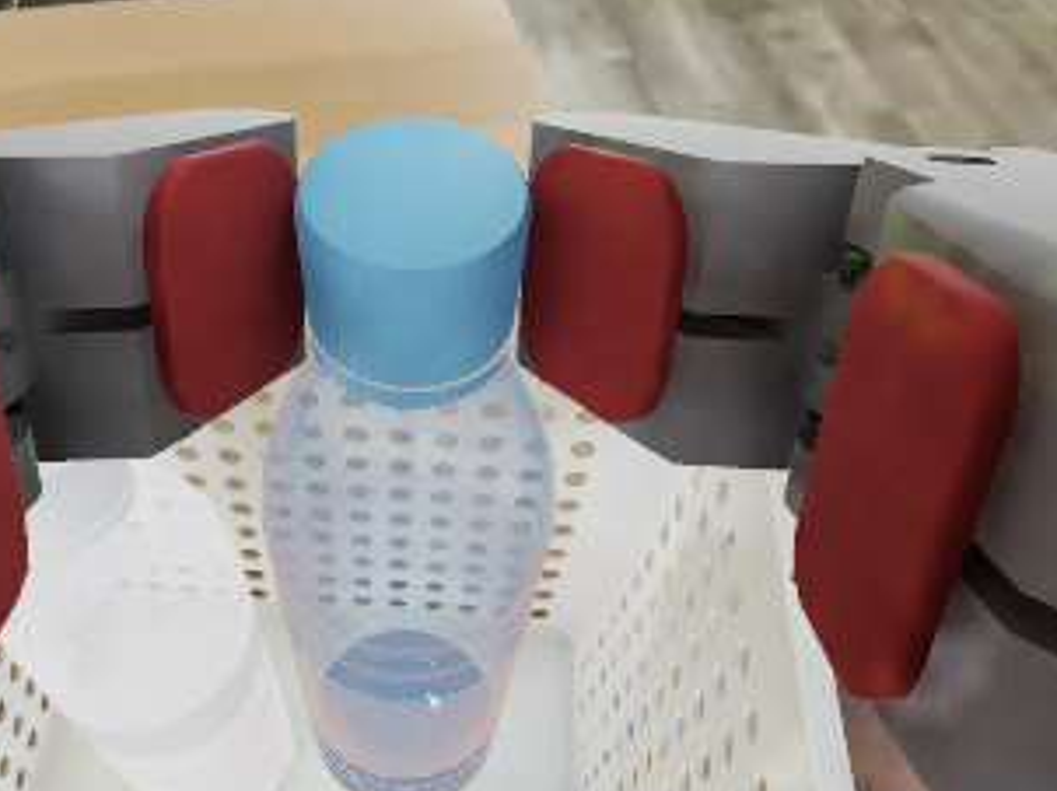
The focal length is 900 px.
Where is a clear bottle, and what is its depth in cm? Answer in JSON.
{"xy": [372, 523], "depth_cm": 14.6}
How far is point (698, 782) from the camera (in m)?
0.232
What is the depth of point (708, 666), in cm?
23.2
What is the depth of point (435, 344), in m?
0.120
